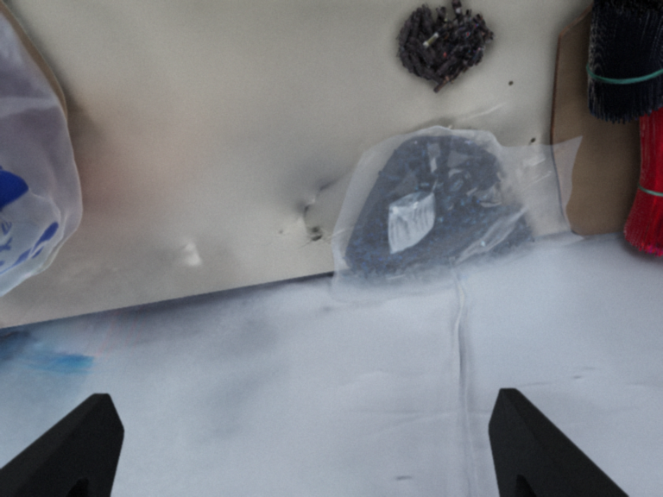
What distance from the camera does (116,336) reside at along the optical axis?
46.0cm

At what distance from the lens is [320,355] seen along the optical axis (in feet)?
1.254

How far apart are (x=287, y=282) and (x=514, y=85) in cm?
26.4

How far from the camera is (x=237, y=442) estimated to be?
33.8 cm

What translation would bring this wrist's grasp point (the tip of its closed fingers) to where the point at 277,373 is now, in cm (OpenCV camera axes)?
(-3.8, 6.8, 28.1)

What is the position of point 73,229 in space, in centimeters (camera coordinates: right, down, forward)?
(-18.0, -1.4, 32.6)

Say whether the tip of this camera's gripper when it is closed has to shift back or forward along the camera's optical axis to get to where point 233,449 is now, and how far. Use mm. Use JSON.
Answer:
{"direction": "forward", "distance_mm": 238}

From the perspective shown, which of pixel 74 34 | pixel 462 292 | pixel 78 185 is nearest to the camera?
pixel 74 34

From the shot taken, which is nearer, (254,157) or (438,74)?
(438,74)

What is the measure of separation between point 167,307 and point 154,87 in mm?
235

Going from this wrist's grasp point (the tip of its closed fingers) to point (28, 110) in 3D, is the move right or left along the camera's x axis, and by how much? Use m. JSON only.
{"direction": "left", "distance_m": 0.180}

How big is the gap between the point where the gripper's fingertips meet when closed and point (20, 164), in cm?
24.9

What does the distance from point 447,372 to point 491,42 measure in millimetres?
230

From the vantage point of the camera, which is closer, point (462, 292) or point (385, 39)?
point (385, 39)

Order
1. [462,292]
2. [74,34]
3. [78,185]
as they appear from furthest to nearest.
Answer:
[462,292] > [78,185] > [74,34]

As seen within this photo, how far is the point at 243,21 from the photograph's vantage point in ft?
0.975

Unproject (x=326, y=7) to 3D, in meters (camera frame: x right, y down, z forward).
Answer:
(-0.003, -0.152, 0.293)

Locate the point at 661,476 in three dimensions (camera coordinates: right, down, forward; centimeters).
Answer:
(18.4, 12.7, 25.9)

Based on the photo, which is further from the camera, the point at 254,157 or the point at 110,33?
the point at 254,157

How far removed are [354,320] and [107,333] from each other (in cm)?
25.3

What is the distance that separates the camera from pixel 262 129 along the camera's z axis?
0.343 m

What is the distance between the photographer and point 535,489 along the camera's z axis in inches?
3.00

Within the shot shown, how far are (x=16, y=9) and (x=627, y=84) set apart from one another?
372 millimetres

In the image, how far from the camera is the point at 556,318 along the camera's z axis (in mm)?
356

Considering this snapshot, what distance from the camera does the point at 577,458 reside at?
7.1cm

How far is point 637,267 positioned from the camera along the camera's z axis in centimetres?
37.6

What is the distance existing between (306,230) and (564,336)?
216 mm
